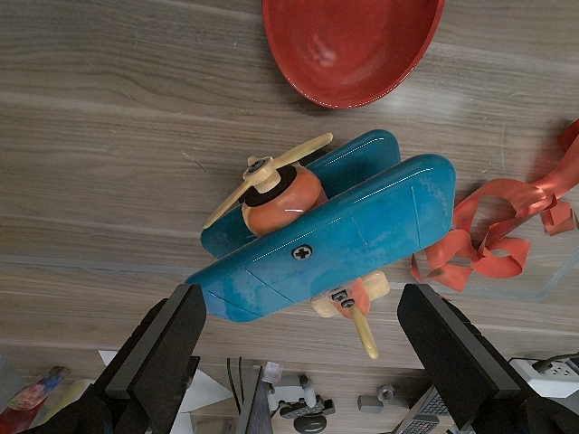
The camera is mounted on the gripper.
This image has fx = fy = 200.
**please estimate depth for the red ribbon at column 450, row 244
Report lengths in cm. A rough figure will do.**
32cm

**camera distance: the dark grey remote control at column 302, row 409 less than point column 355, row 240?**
no

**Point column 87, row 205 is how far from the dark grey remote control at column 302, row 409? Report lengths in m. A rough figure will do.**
0.79m

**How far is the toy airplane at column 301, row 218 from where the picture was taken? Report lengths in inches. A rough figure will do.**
6in

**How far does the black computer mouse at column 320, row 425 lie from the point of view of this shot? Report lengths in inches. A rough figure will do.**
26in

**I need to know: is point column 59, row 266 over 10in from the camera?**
yes

